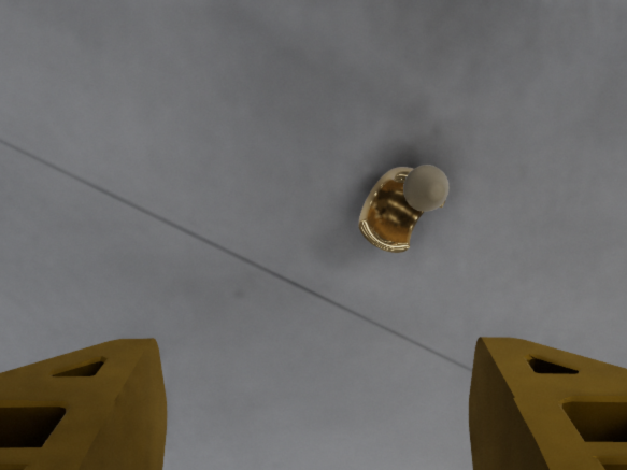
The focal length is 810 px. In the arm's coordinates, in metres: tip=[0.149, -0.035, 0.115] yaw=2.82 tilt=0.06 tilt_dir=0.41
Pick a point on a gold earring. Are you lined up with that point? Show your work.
Gold earring: at (390, 199)
Spot straight below the gripper: (328, 208)
Gap right in the image ≈ 0.010 m
Gap up in the image ≈ 0.004 m
Image right, in the arm's axes = (cos(yaw), sin(yaw)) = (cos(2.82), sin(2.82)) = (-0.949, 0.316)
Image up, in the arm's axes = (-sin(yaw), cos(yaw)) = (-0.316, -0.949)
Move = gap right × image right + gap up × image up = 0.010 × (-0.949, 0.316) + 0.004 × (-0.316, -0.949) = (-0.011, -0.001) m
Goal = tip + move = (0.149, -0.035) + (-0.011, -0.001) = (0.138, -0.036) m
Distance to move = √((-0.011)² + (-0.001)²) = 0.011 m
Lined up (within 0.02 m)? 0.011 < 0.02, so yes
